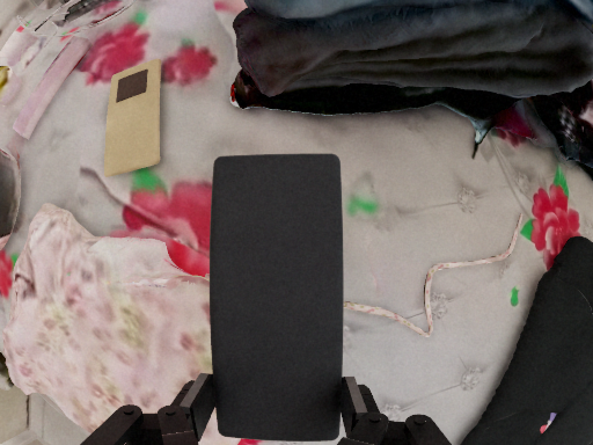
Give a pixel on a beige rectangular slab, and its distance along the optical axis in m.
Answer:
(140,116), 0.287 m

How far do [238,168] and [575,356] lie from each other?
479mm

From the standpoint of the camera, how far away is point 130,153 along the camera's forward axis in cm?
28.1

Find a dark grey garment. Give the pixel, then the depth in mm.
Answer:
(460,55), 161 mm

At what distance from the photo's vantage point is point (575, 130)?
23.5cm

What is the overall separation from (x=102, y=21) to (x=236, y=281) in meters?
0.51

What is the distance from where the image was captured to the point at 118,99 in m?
0.29

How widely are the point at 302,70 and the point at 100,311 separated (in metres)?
0.27

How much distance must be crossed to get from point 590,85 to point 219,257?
1.204ft

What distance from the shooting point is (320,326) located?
0.14 meters

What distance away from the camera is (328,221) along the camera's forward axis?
0.15 m

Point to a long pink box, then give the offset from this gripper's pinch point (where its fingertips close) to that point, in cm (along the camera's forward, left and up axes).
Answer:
(28, 118), offset (14.1, 40.1, 25.3)

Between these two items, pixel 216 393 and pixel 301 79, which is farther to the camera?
pixel 301 79

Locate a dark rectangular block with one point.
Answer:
[263,260]

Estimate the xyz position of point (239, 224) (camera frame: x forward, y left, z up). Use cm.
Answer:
(14.7, 3.0, -0.1)

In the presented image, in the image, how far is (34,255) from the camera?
0.21 metres

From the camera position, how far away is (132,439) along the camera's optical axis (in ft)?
0.27

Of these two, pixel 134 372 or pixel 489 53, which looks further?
pixel 134 372

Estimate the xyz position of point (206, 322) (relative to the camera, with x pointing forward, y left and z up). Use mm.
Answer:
(210, 71, -79)

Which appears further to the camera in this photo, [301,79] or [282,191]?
[301,79]

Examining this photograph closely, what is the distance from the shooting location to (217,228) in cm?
14.7
